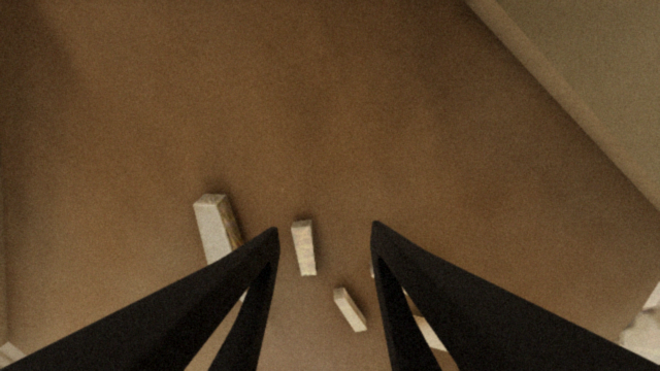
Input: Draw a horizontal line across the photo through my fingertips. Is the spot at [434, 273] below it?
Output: Yes.
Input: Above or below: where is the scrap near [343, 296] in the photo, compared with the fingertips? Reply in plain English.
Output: In the photo, the scrap near [343, 296] is below the fingertips.
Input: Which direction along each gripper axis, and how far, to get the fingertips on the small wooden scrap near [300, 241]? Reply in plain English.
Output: Shift 17 millimetres left, 33 millimetres down and 33 millimetres forward.
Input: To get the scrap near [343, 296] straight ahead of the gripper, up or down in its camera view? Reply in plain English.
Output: Down in the wrist-cam view.
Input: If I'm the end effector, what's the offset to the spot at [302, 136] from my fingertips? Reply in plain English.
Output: 13 millimetres left, 35 millimetres up and 40 millimetres forward in the gripper frame.
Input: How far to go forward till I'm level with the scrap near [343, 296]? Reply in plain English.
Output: 31 millimetres from the fingertips.
